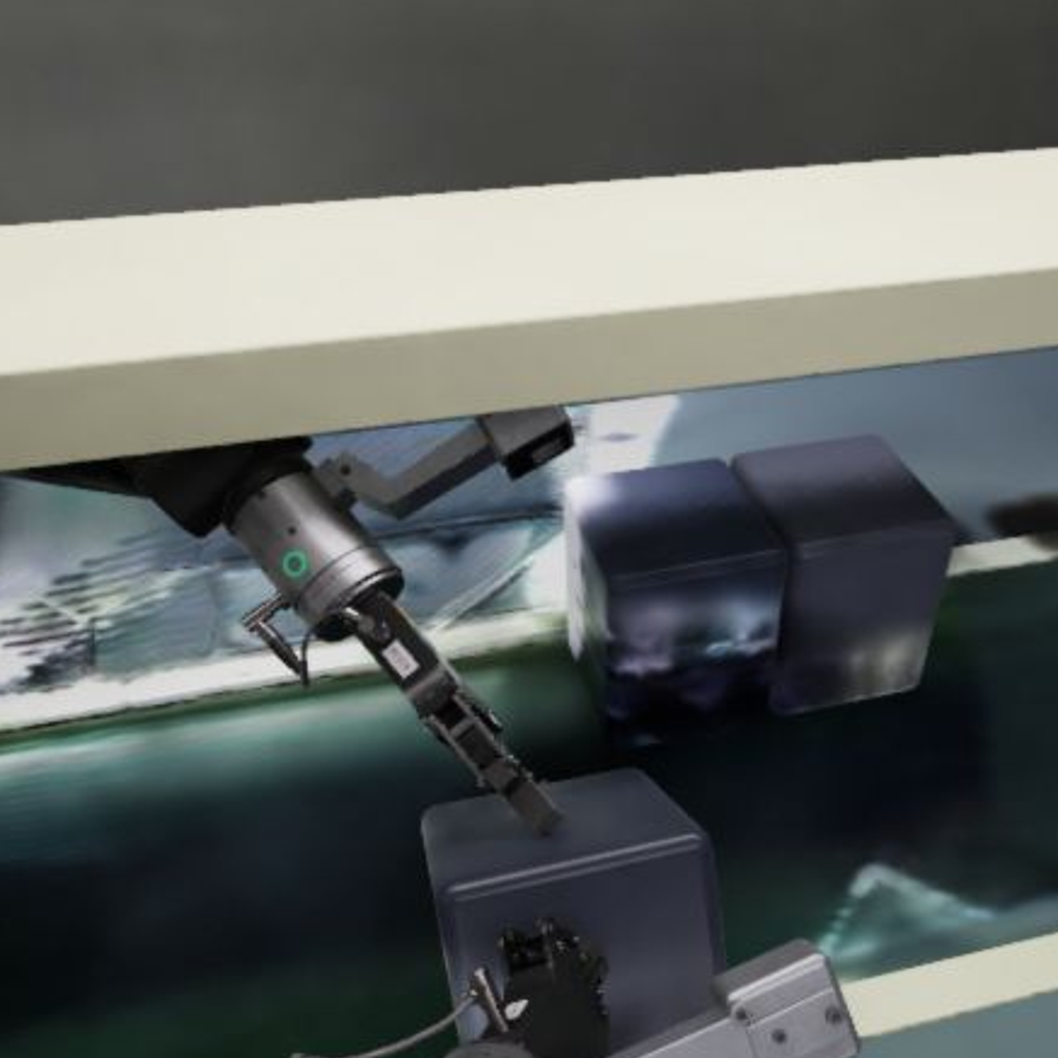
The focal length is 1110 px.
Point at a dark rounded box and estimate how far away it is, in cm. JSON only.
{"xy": [867, 526], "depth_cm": 90.3}
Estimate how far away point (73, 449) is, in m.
0.52
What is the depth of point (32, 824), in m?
0.90
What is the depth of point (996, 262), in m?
0.61
